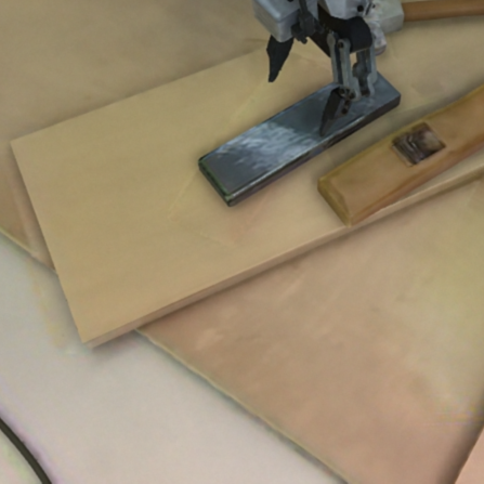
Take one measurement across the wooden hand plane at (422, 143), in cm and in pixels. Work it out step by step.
Physical span ≈ 5.9 cm
Edges: (410, 123), (440, 173)
Span in the image = √((440 − 410)² + (173 − 123)²) = 58 px
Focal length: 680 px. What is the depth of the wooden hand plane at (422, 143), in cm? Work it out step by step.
Distance = focal length × physical span / span in the image = 680 × 5.9 / 58 = 69.2 cm
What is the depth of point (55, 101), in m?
0.762
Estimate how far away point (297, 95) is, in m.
0.748
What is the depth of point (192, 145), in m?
0.713
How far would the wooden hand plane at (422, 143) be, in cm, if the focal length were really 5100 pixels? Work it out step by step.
Distance = focal length × physical span / span in the image = 5100 × 5.9 / 58 = 518.8 cm
